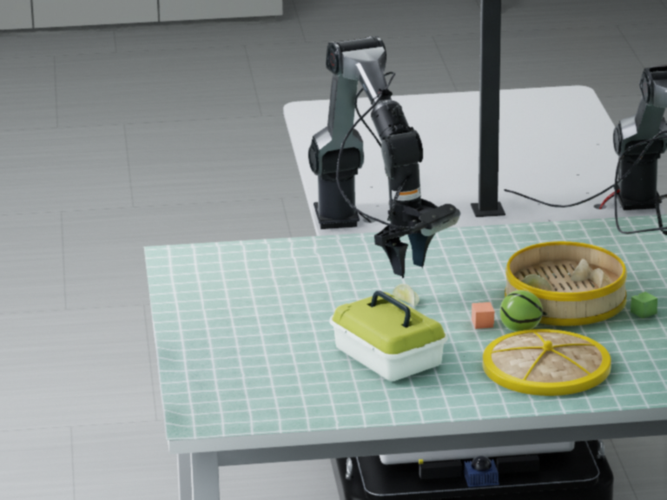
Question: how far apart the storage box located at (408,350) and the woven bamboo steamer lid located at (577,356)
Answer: ~0.29m

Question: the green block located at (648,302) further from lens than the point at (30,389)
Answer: Nope

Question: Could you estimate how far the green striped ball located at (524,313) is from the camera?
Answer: ~4.36m

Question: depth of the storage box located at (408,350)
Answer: ~4.22m

